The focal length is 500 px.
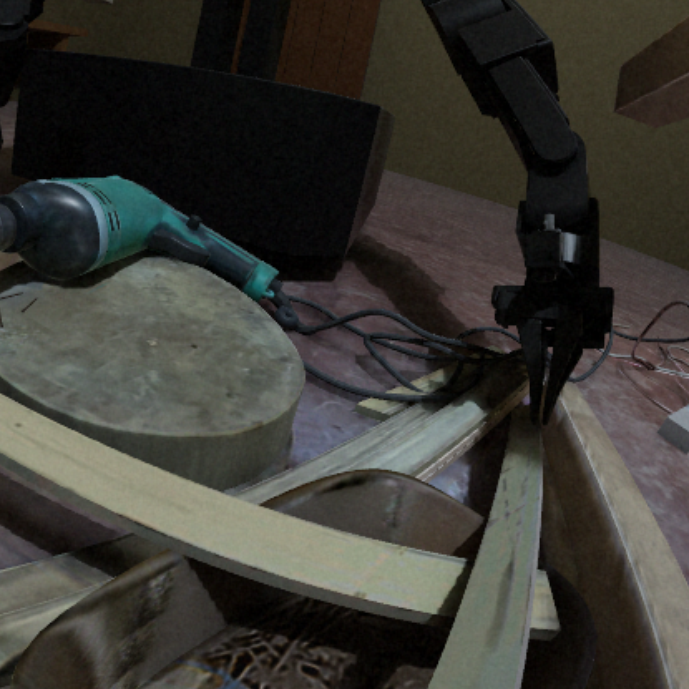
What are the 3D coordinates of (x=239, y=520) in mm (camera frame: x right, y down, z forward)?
(-38, 70, 185)

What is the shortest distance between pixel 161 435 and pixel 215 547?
0.11 m

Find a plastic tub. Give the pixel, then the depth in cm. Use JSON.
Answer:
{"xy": [77, 661], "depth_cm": 13.0}

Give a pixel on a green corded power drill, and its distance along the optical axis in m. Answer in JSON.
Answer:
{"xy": [57, 215], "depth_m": 0.326}

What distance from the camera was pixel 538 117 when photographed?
41.5 cm

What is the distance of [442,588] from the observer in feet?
0.60

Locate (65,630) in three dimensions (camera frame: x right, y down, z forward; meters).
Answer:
(-0.081, 0.097, 0.125)

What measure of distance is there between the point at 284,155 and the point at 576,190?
0.34 m

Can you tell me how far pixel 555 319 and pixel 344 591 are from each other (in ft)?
0.90

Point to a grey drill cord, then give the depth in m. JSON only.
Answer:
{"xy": [286, 317], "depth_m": 0.517}

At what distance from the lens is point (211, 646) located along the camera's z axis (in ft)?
0.64

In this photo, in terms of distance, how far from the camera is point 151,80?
545 mm

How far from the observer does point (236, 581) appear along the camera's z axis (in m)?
0.20

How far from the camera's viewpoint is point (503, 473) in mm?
290

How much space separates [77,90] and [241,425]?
0.58 m

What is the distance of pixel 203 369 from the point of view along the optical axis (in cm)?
32.7

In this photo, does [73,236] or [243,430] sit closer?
[243,430]

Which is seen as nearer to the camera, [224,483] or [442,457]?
[224,483]

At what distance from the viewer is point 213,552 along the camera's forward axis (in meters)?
0.17

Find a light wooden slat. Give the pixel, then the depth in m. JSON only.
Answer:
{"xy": [127, 502], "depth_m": 0.172}

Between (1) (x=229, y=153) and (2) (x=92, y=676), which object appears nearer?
(2) (x=92, y=676)
